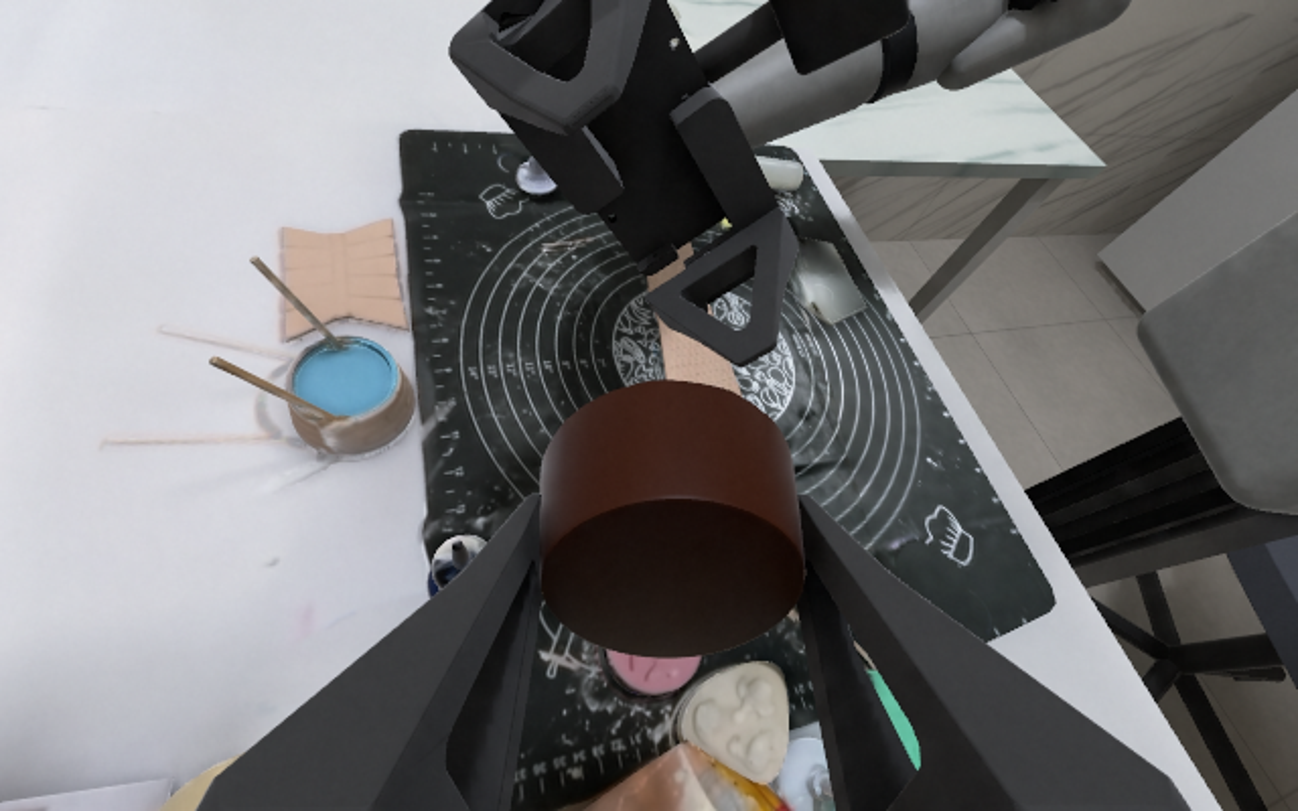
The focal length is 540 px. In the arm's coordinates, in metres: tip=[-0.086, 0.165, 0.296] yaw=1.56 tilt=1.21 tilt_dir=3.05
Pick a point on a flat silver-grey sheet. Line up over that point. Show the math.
Flat silver-grey sheet: at (822, 284)
Going straight down, the gripper lands at: (580, 636)
Error right in the image ~ 0.194 m
Error up in the image ~ 0.294 m
Image right, in the arm's axes = (cos(yaw), sin(yaw)) = (cos(1.56), sin(1.56)) = (0.011, 1.000)
Image up, in the arm's axes = (-sin(yaw), cos(yaw)) = (-1.000, 0.011)
Move = error right * image right + error up * image up = 0.194 * (0.011, 1.000) + 0.294 * (-1.000, 0.011) = (-0.292, 0.197) m
Goal = tip + move = (-0.086, 0.165) + (-0.292, 0.197) = (-0.378, 0.362) m
Length of the move = sqrt((-0.292)**2 + 0.197**2) = 0.352 m
Lined up before the move (within 0.02 m)? 0.352 >= 0.02, so no
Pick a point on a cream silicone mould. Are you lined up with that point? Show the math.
Cream silicone mould: at (735, 708)
Going straight down, the gripper lands at: (580, 636)
Error right in the image ~ 0.081 m
Error up in the image ~ -0.034 m
Image right, in the arm's axes = (cos(yaw), sin(yaw)) = (cos(1.56), sin(1.56)) = (0.011, 1.000)
Image up, in the arm's axes = (-sin(yaw), cos(yaw)) = (-1.000, 0.011)
Move = error right * image right + error up * image up = 0.081 * (0.011, 1.000) + (-0.034) * (-1.000, 0.011) = (0.035, 0.081) m
Goal = tip + move = (-0.086, 0.165) + (0.035, 0.081) = (-0.051, 0.246) m
Length of the move = sqrt(0.035**2 + 0.081**2) = 0.088 m
Lined up (within 0.02 m)? 0.088 >= 0.02, so no
